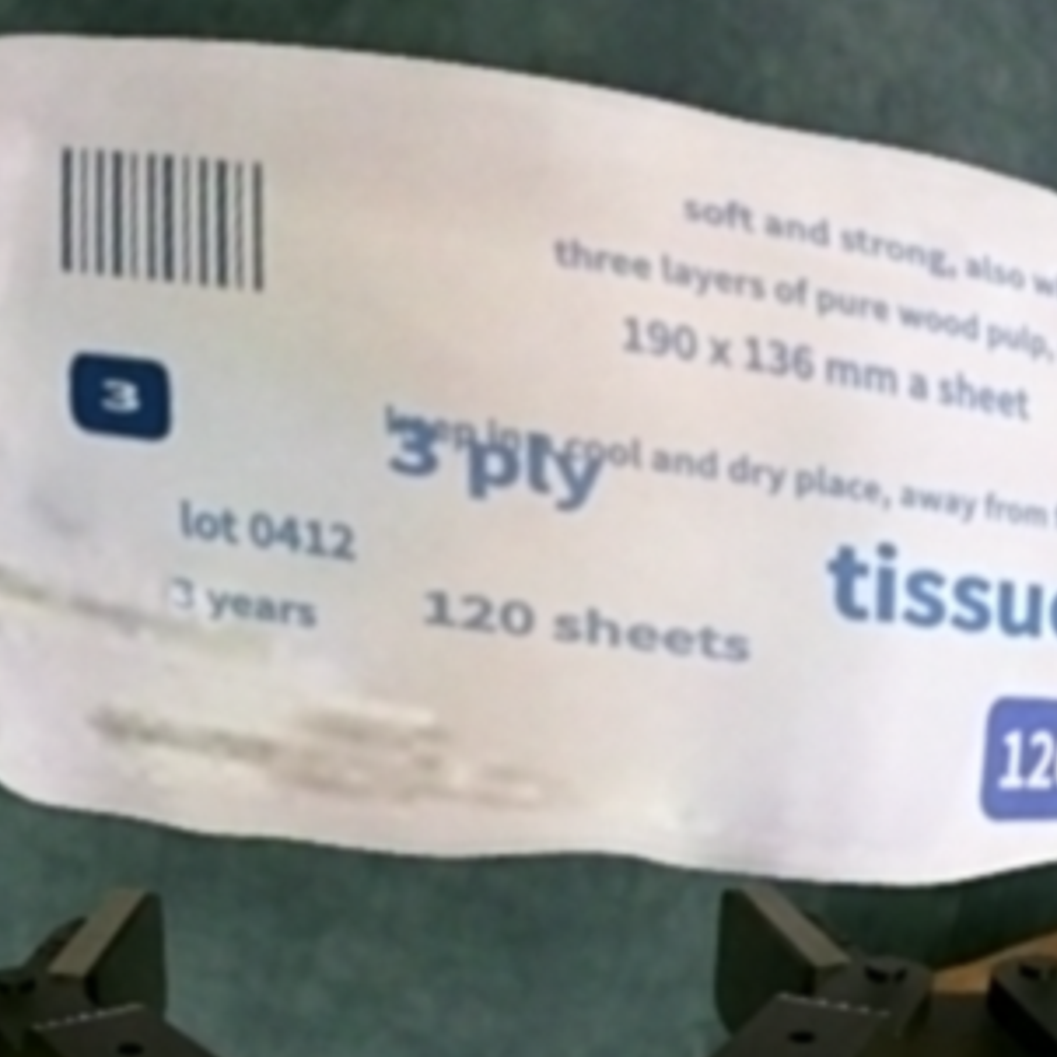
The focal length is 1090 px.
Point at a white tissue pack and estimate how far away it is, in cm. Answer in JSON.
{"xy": [803, 376], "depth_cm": 15.6}
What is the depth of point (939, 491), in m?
0.157
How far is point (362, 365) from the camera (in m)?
0.156
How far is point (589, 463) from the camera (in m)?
0.157
